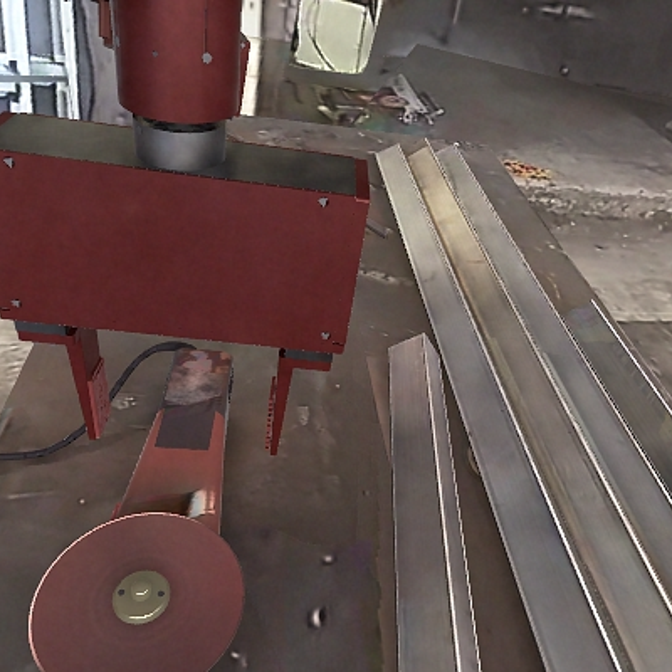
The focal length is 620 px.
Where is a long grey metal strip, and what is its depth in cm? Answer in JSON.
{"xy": [442, 647], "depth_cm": 38.7}
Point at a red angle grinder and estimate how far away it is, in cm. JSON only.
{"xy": [140, 605], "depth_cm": 32.1}
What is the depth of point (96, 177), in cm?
24.7
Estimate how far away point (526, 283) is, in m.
0.769
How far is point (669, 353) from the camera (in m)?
2.145
